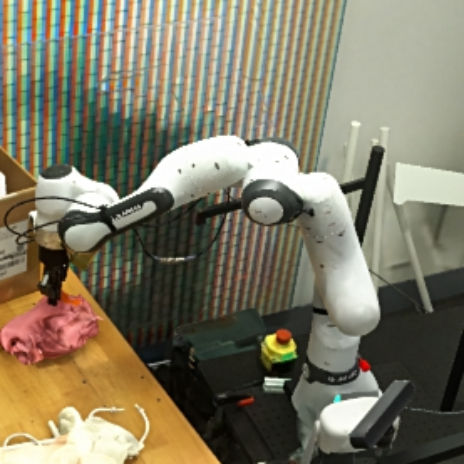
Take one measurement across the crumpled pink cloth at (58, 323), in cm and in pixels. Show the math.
True size: about 20.7 cm
Opposite edges: (15, 355), (88, 302)
Size in pixels = sqrt((88 - 15)^2 + (355 - 302)^2) = 90 px
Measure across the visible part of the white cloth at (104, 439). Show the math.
True size: about 18.3 cm
Opposite edges: (58, 415), (134, 455)
Size in pixels = sqrt((134 - 58)^2 + (455 - 415)^2) = 86 px
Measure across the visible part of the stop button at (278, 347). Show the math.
True size: about 11.0 cm
Opposite edges: (278, 331), (278, 374)
Size in pixels = 374 - 331 = 43 px
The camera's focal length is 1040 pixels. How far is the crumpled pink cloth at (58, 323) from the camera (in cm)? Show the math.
Depth = focal length * true size / size in pixels = 1040 * 20.7 / 90 = 239.2 cm
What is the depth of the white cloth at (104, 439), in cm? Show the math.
Depth = focal length * true size / size in pixels = 1040 * 18.3 / 86 = 221.3 cm
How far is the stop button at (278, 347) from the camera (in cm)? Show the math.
Depth = focal length * true size / size in pixels = 1040 * 11.0 / 43 = 266.0 cm
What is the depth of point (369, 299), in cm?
215.5
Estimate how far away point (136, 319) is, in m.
3.40
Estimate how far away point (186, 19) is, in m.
2.92
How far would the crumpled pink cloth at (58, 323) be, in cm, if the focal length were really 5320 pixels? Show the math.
Depth = focal length * true size / size in pixels = 5320 * 20.7 / 90 = 1223.6 cm
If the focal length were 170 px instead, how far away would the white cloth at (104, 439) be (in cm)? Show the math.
Depth = focal length * true size / size in pixels = 170 * 18.3 / 86 = 36.2 cm
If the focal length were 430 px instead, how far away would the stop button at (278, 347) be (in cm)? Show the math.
Depth = focal length * true size / size in pixels = 430 * 11.0 / 43 = 110.0 cm
